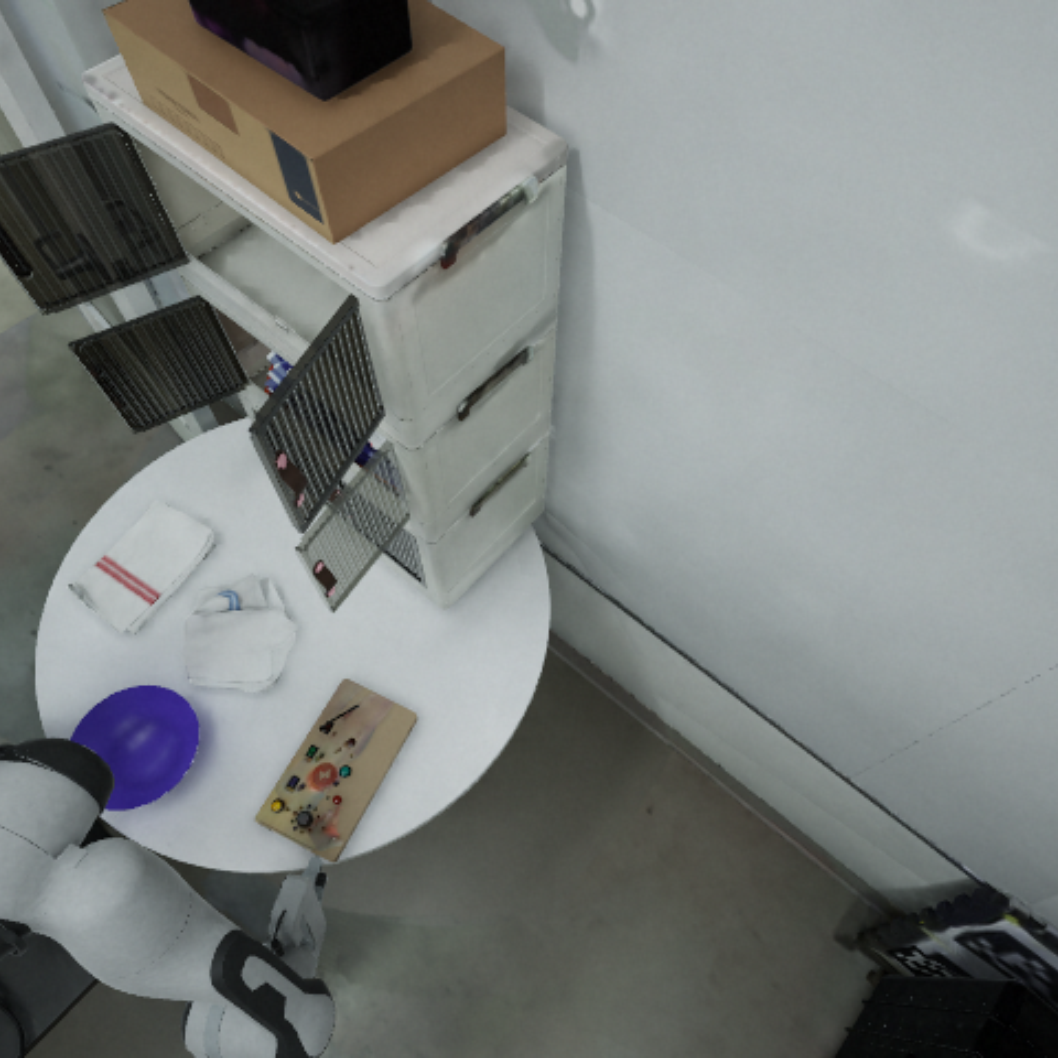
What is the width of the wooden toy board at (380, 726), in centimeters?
15.0
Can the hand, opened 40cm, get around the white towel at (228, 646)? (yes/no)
yes
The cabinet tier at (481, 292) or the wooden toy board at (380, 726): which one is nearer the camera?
cabinet tier
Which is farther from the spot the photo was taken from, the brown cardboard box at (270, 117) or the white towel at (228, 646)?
white towel
